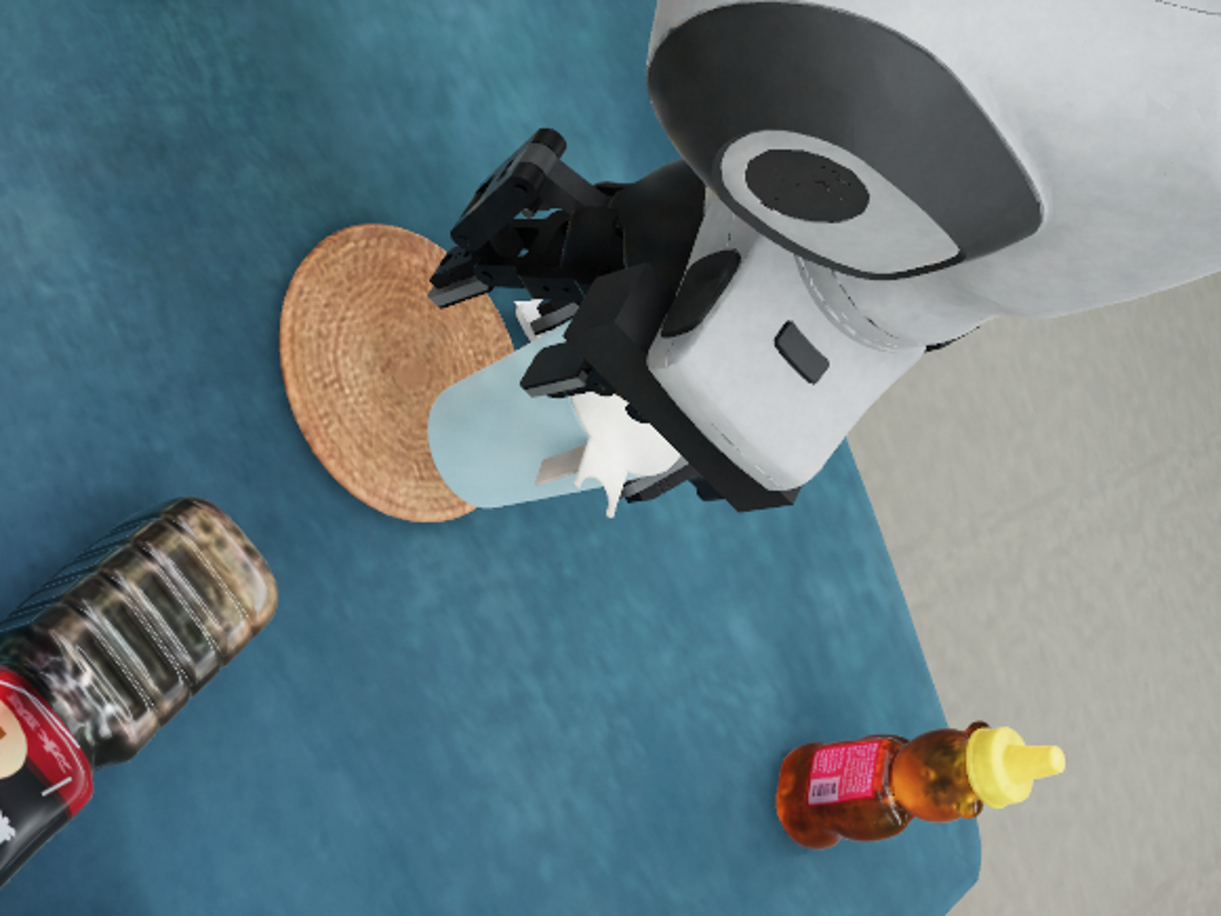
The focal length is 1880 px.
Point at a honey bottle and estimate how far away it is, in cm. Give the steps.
Pixel: (813, 797)
Endpoints: (878, 735), (891, 837)
Size in pixels = sqrt((891 - 878)**2 + (837 - 735)**2) = 103 px
Actual size ~ 5.6 cm
Distance from the camera = focal length * actual size / size in pixels = 1880 * 5.6 / 103 = 102.2 cm
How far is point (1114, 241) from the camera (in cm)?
49.2
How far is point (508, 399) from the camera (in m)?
0.838
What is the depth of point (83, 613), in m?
0.723
